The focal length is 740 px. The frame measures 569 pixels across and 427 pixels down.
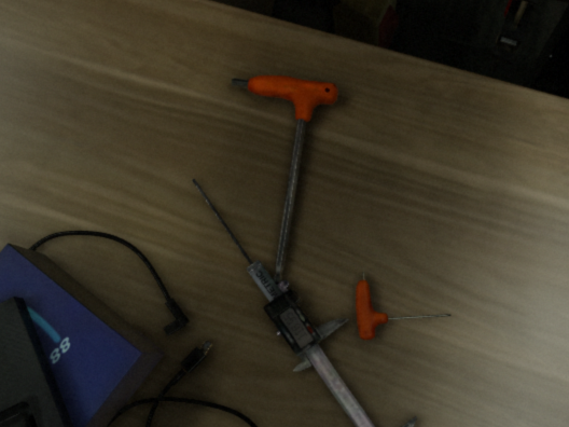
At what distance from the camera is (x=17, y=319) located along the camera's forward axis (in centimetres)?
68.6

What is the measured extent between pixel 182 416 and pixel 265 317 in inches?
5.09

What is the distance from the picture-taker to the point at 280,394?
0.75m

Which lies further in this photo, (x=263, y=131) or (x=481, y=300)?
(x=263, y=131)

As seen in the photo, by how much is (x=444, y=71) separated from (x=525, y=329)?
28.6 cm

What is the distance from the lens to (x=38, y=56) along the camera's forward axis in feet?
2.79

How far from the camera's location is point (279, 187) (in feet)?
2.59

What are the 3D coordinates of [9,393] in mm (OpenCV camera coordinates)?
(-245, 160, 673)

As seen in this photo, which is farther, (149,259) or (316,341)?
(149,259)

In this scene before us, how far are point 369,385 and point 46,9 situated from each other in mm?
552

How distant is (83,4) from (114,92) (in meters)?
0.11

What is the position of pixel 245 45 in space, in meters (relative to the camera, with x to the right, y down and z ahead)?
(-0.043, -0.186, 0.825)

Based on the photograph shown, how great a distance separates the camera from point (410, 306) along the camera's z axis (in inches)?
29.53

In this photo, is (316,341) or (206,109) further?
(206,109)

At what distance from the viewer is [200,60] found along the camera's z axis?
2.714 ft

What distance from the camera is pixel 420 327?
2.444 feet

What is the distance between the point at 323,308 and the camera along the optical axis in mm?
759
